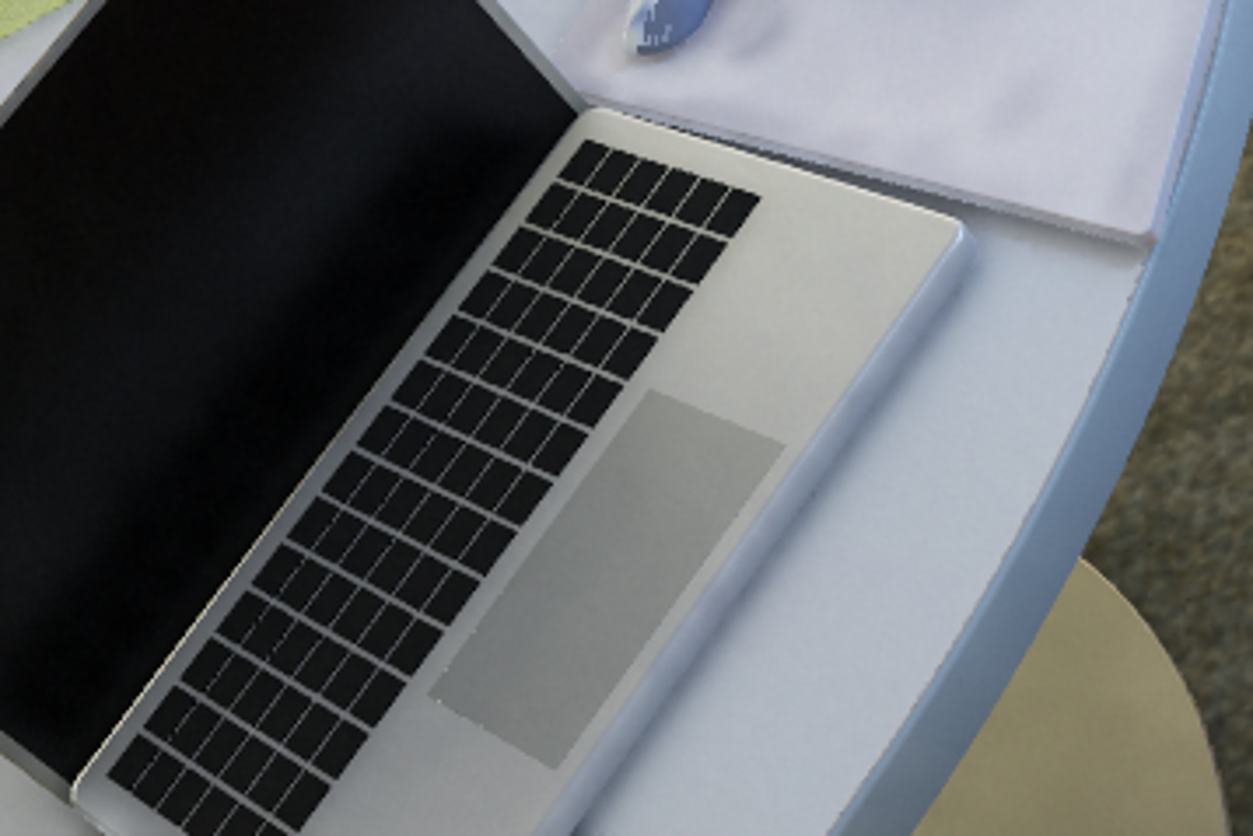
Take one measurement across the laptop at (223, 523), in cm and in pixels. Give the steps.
True size ≈ 32.8 cm
Edges: (40, 783), (549, 60)
Size in the image = √((549 - 40)² + (783 - 60)²) = 884 px
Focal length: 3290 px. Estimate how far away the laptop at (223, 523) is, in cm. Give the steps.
Depth = focal length · true size / size in the image = 3290 · 32.8 / 884 = 122.1 cm
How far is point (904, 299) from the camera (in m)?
1.090
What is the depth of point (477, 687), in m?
1.089
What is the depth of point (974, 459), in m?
1.045
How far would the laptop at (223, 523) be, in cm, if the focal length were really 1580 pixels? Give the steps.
Depth = focal length · true size / size in the image = 1580 · 32.8 / 884 = 58.6 cm
